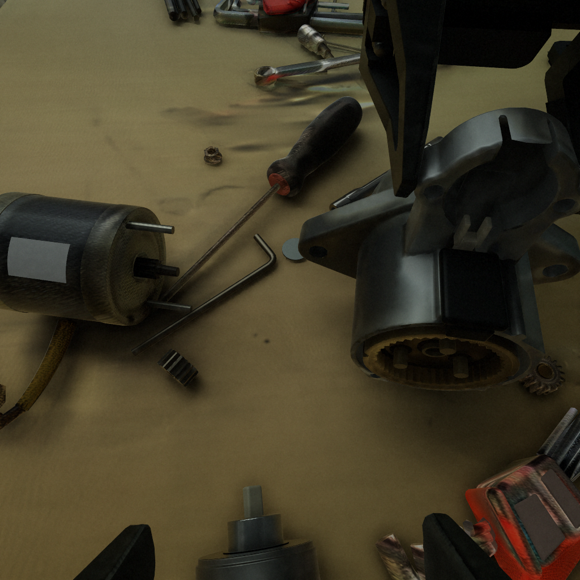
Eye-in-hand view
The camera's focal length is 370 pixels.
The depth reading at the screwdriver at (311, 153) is 28.1 cm.
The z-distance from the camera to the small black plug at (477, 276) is 13.1 cm.
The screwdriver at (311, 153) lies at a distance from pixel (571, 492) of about 24.9 cm.
